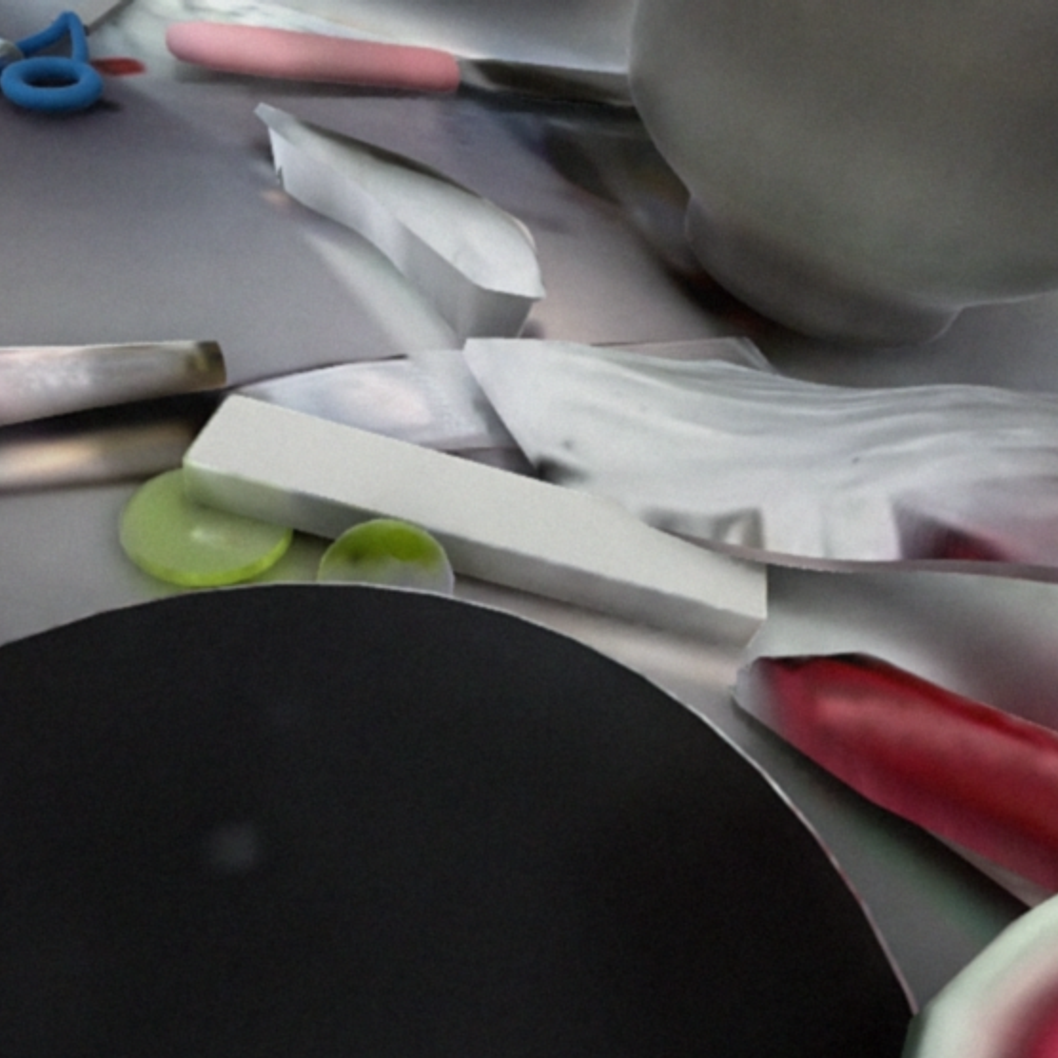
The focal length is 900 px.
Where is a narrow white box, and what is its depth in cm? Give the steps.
Location: (240, 455)
Edge pixels: (194, 442), (766, 596)
Size in the image = √((766 - 194)² + (596 - 442)²) = 592 px
Actual size ≈ 13.5 cm
Depth = focal length · actual size / size in the image = 900 · 13.5 / 592 = 20.5 cm
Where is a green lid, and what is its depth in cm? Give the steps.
Location: (176, 535)
Edge pixels: (127, 500), (260, 571)
Size in the image = √((260 - 127)² + (571 - 500)²) = 151 px
Actual size ≈ 3.4 cm
Depth = focal length · actual size / size in the image = 900 · 3.4 / 151 = 20.3 cm
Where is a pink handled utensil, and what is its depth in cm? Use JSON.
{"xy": [288, 63], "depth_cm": 35.2}
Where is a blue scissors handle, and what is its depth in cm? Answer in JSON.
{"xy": [54, 99], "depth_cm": 30.0}
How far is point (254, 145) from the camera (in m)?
0.32
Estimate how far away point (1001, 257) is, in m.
0.26
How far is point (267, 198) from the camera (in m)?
0.30
